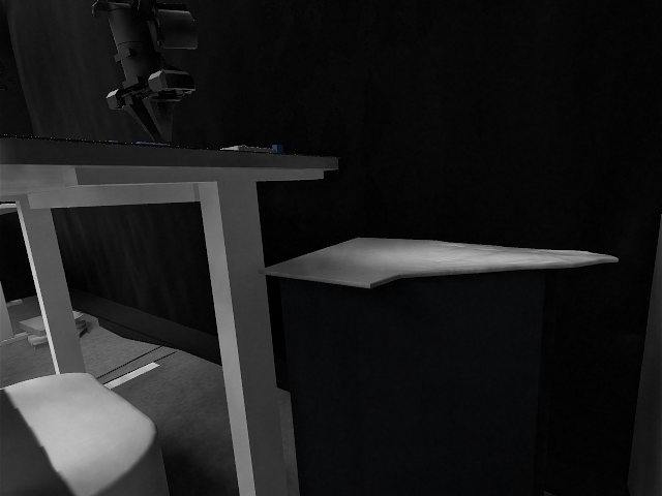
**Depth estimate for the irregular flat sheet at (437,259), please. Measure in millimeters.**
569

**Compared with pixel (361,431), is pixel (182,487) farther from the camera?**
Yes

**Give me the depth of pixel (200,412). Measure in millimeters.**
1252

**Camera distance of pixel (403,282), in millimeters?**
507

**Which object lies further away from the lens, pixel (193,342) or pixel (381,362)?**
pixel (193,342)

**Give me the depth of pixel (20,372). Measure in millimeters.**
1641

